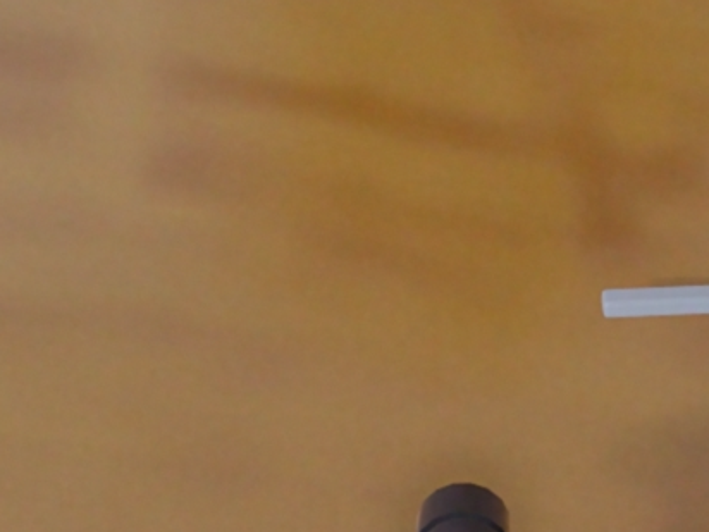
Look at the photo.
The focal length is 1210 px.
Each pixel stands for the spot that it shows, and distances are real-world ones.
distance point (107,431) and point (537,386)
Reply in plain English.
=> Measured in 3D, the distance from point (107,431) to point (537,386) is 5.0 centimetres.
How far is point (623,446) from me, looking through this camera? Reply in plain English.
=> The estimated depth of point (623,446) from the camera is 13.6 centimetres.
How far away from the viewer does point (135,157) sit? Reply in plain English.
=> In this image, the depth of point (135,157) is roughly 12.6 centimetres.
